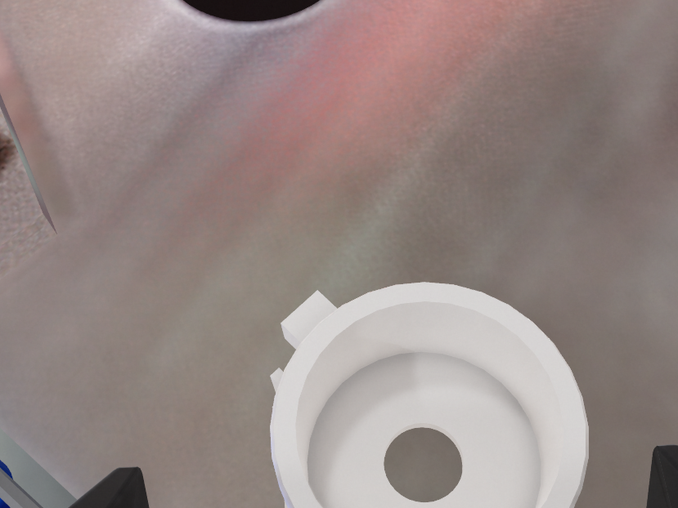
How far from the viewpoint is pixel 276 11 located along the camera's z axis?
0.294 m

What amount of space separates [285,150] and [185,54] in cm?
3.0

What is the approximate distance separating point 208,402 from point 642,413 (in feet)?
0.222

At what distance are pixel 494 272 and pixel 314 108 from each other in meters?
0.046

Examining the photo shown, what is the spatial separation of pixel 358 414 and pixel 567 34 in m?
0.094

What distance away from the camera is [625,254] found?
0.161 metres

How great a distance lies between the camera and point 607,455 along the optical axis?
0.146m

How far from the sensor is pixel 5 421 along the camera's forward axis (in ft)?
0.502

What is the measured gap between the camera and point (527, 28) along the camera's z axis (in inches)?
7.17

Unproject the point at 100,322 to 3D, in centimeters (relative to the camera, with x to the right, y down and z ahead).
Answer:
(-3.9, 1.1, 16.0)

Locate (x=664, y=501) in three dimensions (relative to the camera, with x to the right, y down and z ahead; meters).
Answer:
(0.037, 0.028, 0.110)

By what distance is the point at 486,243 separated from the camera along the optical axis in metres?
0.163

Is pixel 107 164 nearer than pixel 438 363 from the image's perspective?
No

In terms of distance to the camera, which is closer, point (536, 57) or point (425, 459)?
point (425, 459)

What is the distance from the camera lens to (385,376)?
0.412ft

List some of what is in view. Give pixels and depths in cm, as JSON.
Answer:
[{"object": "white plastic cup", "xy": [339, 441], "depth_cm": 12.2}]

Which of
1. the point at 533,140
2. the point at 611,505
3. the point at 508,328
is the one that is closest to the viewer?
the point at 508,328

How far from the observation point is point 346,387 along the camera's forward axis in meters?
0.125
